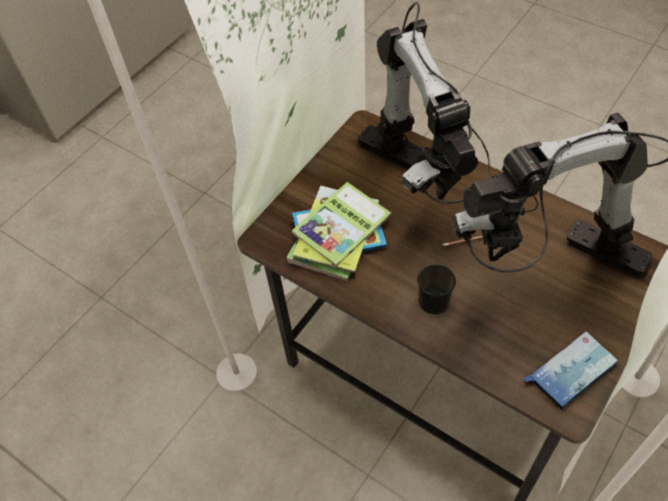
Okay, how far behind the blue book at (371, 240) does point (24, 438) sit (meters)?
0.55 m.

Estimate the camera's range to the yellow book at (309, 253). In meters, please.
1.83 m.

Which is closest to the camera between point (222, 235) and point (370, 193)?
Point (370, 193).

